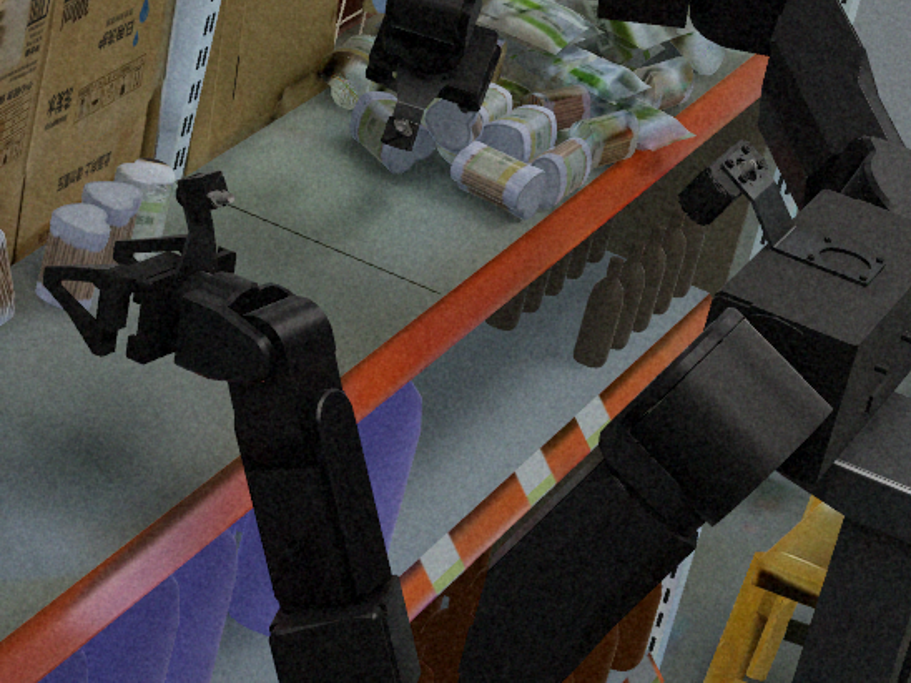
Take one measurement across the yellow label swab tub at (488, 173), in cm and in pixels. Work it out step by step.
Actual span ≈ 4.7 cm
Edges: (478, 196), (499, 151)
Span in pixels = √((499 - 478)² + (196 - 151)²) = 50 px
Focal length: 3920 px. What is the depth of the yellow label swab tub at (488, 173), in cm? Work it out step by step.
Distance from the camera = focal length × actual span / span in pixels = 3920 × 4.7 / 50 = 368.5 cm
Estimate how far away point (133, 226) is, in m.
3.28
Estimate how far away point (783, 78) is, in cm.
323.2
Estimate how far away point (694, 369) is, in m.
2.72
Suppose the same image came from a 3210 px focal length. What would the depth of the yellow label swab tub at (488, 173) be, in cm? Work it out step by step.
Distance from the camera = focal length × actual span / span in pixels = 3210 × 4.7 / 50 = 301.7 cm
